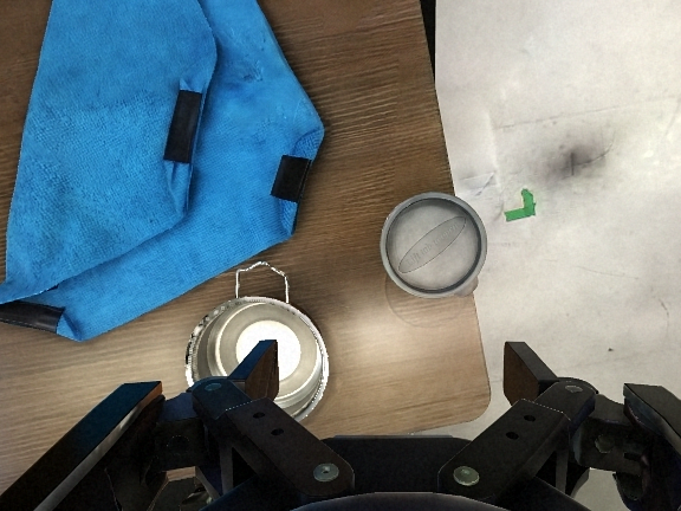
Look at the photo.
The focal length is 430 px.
Input: distance from camera to the surface at (x=375, y=359)? Give it in centimeters.
Output: 32.7 centimeters
Input: Tell me if the surface at (x=254, y=166) is nearer to the camera than 14 centimeters. Reply YES or NO.
Output: NO
Input: The blue cloth seen at (x=133, y=88) — depth? Give it in centimeters.
Output: 31.5 centimeters
Input: What's the spatial distance between the blue cloth seen at (x=133, y=88) and the surface at (x=75, y=79)? Give it in centimeters.
Output: 3.8 centimeters
Input: Distance of the surface at (x=326, y=172) from the lens? Give it in centimeters.
Output: 31.4 centimeters
